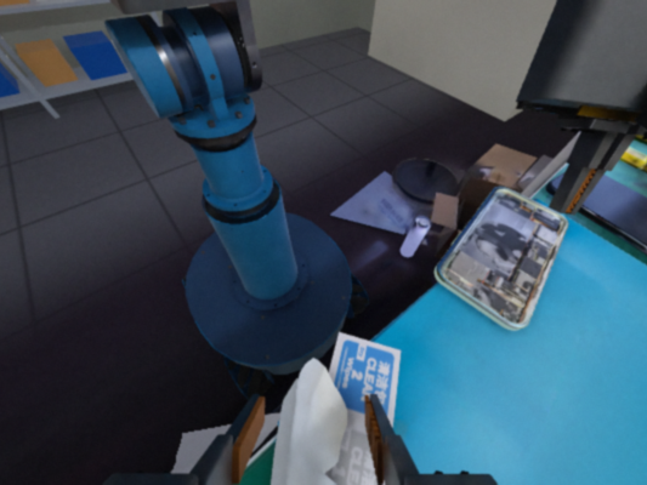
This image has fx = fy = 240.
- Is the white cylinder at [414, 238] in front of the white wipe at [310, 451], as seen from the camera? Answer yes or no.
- No.
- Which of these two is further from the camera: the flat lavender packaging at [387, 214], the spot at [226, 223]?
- Of the flat lavender packaging at [387, 214] and the spot at [226, 223], the camera is farther from the flat lavender packaging at [387, 214].
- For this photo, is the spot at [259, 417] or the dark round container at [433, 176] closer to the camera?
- The spot at [259, 417] and the dark round container at [433, 176] differ in depth, and the closer of them is the spot at [259, 417].
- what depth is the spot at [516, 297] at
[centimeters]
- The distance from the camera to the spot at [516, 297] is 18.7 cm.
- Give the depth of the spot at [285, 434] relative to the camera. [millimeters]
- In this image, the depth of the spot at [285, 434] is roughly 143 mm.
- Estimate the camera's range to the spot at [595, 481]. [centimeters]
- The range from the camera to the spot at [595, 481] is 13.2 cm.
